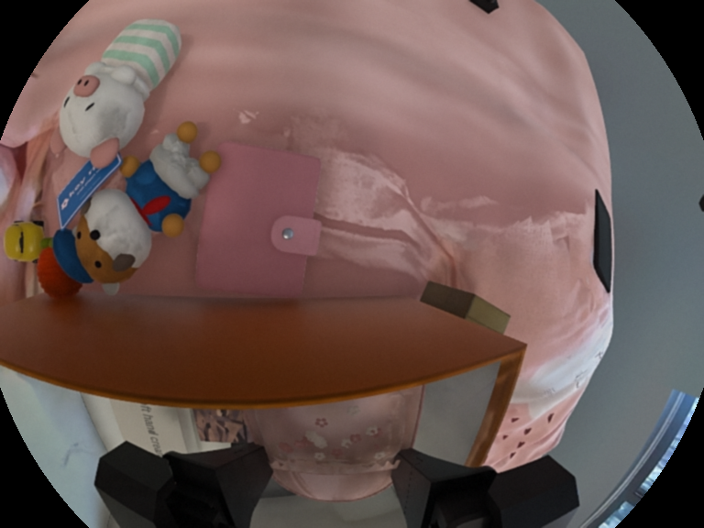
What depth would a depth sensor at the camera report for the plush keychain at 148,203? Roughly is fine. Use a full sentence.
The plush keychain at 148,203 is at a depth of 11 cm.
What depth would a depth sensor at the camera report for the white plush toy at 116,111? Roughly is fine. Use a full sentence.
The white plush toy at 116,111 is at a depth of 8 cm.
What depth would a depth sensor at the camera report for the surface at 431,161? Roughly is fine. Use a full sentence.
The surface at 431,161 is at a depth of 20 cm.
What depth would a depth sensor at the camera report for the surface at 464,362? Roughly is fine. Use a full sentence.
The surface at 464,362 is at a depth of 8 cm.
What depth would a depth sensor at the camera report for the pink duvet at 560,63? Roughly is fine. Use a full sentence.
The pink duvet at 560,63 is at a depth of 26 cm.
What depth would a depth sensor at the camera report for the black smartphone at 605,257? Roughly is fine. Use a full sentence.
The black smartphone at 605,257 is at a depth of 22 cm.
